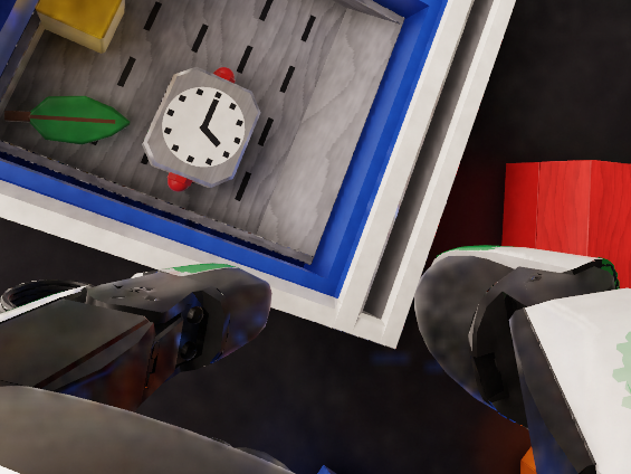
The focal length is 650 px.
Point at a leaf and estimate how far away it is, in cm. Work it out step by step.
Position in the image: (57, 125)
Opposite edges: (67, 96), (67, 142)
Size in the image = 142 - 96 = 46 px
Physical size ≈ 1.4 cm
Depth = focal length * physical size / size in the image = 650 * 1.4 / 46 = 19.8 cm
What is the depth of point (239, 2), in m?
0.221
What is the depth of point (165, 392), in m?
0.221
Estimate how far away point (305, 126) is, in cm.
22.6
